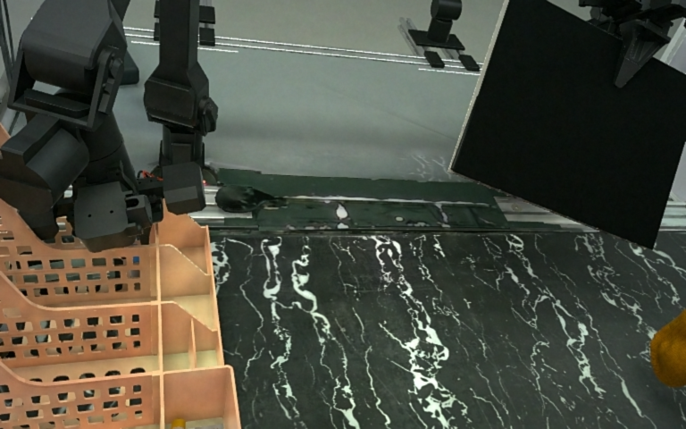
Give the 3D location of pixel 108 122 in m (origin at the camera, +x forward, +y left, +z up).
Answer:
(0.548, 0.219, 0.086)

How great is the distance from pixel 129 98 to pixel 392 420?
698 mm

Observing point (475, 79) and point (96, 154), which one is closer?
point (96, 154)

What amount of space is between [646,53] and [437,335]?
1.430 feet

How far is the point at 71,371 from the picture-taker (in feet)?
1.956

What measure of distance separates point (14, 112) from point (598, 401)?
92.7 centimetres

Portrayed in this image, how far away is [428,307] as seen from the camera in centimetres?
76.5

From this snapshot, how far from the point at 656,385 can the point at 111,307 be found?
0.658 meters

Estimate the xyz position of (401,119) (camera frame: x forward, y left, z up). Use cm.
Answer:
(112.9, -11.3, 18.3)

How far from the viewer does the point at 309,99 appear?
44.00 inches

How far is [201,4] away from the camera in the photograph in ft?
4.460

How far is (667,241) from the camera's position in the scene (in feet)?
3.235

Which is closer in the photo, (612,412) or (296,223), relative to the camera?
(612,412)

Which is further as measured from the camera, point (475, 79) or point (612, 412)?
point (475, 79)

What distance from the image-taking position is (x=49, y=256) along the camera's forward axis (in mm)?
606

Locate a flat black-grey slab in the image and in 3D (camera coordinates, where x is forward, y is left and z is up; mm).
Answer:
[553,121], at (711, -255, 113)

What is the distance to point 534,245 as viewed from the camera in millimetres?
908

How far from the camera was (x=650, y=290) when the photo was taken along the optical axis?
0.880m
